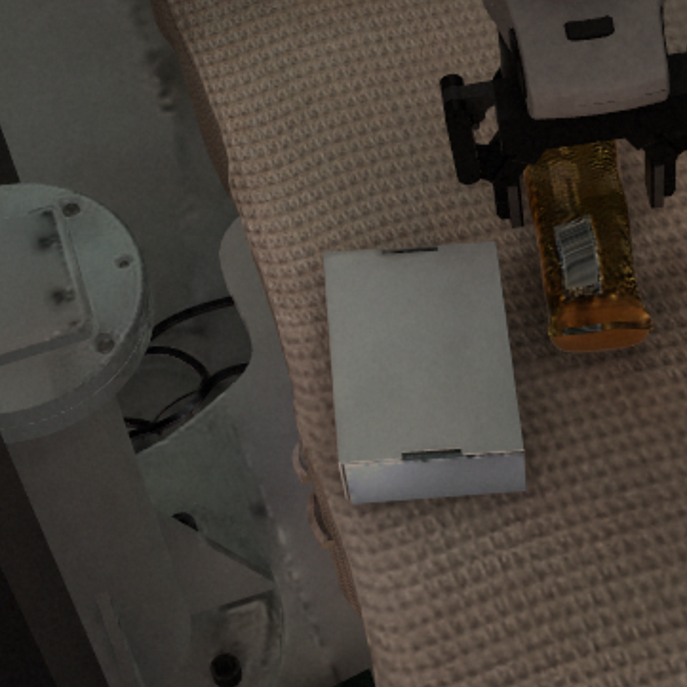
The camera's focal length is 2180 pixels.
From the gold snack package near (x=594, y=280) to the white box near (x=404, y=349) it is 4 inches.
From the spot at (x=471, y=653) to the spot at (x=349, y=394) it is 6 inches.
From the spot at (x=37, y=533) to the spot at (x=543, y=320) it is 16 inches.
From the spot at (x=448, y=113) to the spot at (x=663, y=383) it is 7 inches.
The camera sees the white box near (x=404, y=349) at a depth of 44 inches.
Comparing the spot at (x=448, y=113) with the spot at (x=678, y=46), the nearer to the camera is the spot at (x=448, y=113).
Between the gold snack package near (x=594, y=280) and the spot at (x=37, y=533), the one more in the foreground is the gold snack package near (x=594, y=280).
